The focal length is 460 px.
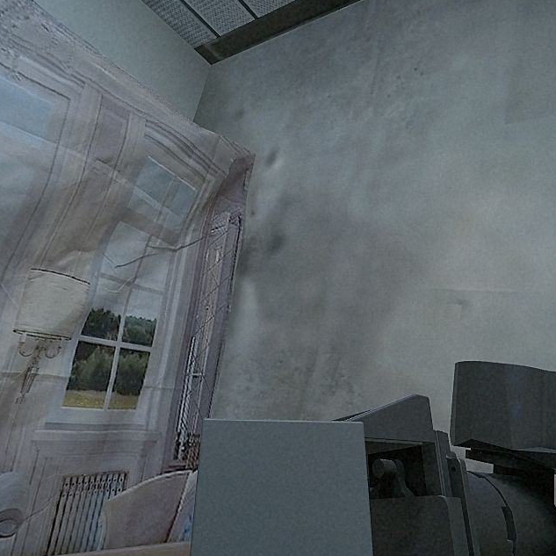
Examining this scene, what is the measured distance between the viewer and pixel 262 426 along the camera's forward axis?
0.147 m

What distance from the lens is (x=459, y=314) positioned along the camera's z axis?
922 millimetres

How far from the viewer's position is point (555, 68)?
975mm

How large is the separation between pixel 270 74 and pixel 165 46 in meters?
0.458

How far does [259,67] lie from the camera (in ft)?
5.576

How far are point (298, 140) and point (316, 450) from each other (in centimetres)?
136.6

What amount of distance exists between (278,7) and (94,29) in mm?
625

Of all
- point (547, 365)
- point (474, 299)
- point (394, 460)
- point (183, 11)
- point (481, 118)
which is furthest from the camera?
point (183, 11)

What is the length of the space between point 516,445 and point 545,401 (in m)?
0.032

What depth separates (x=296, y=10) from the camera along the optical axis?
1563mm

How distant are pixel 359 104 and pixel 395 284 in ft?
1.879

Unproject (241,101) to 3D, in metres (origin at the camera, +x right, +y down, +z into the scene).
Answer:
(-0.132, -0.650, 1.696)

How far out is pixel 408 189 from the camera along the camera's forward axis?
3.622 ft

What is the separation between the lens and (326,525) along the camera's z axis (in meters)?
0.134

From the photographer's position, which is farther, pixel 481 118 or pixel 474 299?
pixel 481 118

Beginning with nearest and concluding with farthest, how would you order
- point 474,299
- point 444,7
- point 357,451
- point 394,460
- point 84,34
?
1. point 357,451
2. point 394,460
3. point 474,299
4. point 444,7
5. point 84,34

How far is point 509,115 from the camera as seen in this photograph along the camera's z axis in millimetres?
1005

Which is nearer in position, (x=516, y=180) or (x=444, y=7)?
(x=516, y=180)

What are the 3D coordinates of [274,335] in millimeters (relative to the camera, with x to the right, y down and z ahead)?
(-9, 152, 1207)

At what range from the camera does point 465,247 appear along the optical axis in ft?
3.166

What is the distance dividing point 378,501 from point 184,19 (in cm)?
189.3

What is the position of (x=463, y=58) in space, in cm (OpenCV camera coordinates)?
(45.7, -54.1, 113.4)

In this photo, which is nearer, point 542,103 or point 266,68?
point 542,103
